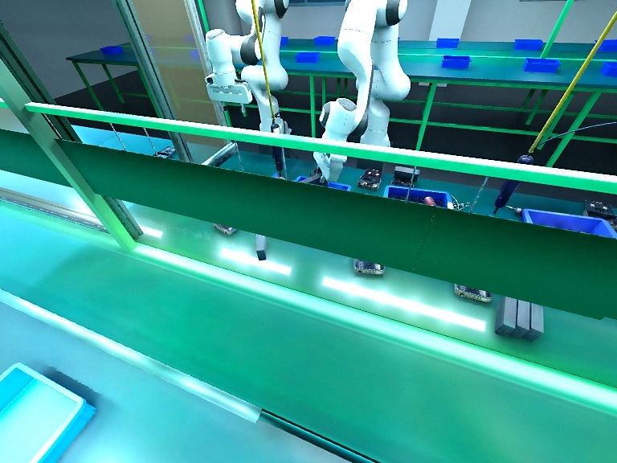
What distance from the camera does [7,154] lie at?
886 millimetres

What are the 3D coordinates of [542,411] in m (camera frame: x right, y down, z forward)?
(0.529, 0.407, 0.601)

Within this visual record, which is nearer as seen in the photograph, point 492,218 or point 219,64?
point 492,218

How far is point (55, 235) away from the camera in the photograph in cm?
110.2

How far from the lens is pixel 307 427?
1.970 ft

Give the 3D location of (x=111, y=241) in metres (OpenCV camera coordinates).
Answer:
(-0.788, 0.040, 1.063)

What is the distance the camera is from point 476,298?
798 mm

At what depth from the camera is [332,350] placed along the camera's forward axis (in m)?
0.718

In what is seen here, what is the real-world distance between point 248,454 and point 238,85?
1.222 m

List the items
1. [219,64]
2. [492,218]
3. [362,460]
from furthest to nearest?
[219,64], [362,460], [492,218]

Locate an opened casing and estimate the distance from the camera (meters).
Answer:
(369, 178), 1.255 meters

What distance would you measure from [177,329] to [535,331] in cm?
96.9

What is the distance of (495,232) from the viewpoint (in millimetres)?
441

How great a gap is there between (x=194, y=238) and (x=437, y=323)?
0.902m

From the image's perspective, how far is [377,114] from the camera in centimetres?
126.8

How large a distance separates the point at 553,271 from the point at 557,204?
0.902 metres

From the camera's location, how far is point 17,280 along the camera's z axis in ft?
3.080

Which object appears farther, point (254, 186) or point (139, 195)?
point (139, 195)
